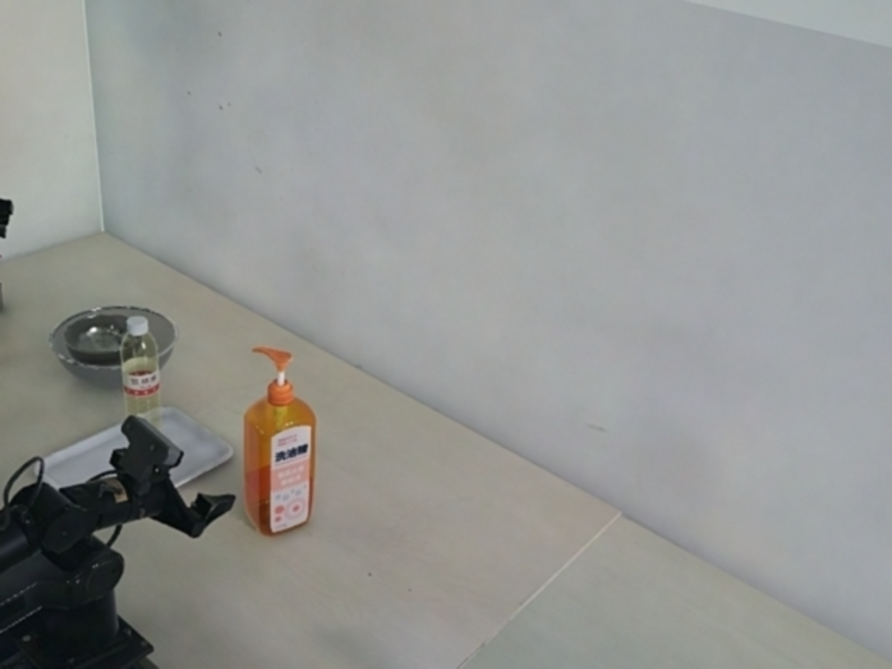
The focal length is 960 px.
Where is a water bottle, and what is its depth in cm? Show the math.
Location: (140, 375)
Endpoints: (122, 375), (158, 373)
Span in pixels = √((158 − 122)² + (375 − 373)²) = 36 px
True span ≈ 5.4 cm
Distance = focal length × true span / span in pixels = 960 × 5.4 / 36 = 144.0 cm
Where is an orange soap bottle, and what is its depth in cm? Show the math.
Location: (286, 499)
Endpoints: (244, 441), (314, 441)
Span in pixels = 314 − 244 = 70 px
True span ≈ 9.9 cm
Distance = focal length × true span / span in pixels = 960 × 9.9 / 70 = 135.8 cm
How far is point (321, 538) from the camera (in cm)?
143.0
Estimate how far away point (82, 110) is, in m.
2.09
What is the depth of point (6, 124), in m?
1.96
